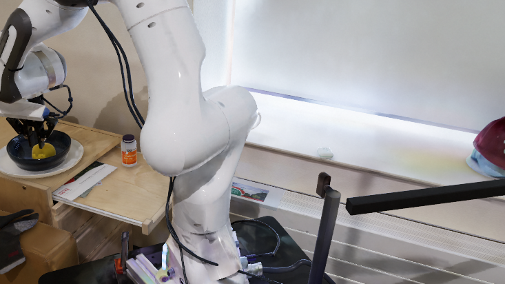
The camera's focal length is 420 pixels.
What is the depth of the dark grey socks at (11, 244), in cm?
108.6
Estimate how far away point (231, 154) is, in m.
0.755
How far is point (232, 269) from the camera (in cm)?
76.8
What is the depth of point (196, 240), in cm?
78.7
